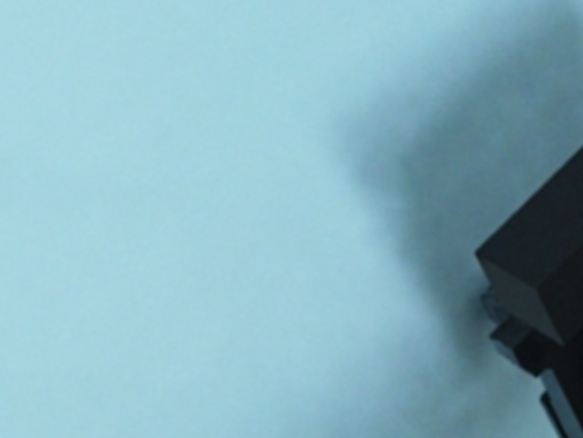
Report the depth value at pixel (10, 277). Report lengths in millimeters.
876 mm
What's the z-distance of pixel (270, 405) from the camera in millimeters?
968 mm
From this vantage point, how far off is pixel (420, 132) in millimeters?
943 mm
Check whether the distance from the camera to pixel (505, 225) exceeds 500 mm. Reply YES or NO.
YES
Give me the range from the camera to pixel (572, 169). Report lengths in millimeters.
826 mm
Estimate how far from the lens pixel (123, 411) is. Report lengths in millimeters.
931 mm
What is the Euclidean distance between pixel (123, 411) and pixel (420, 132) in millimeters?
128 mm
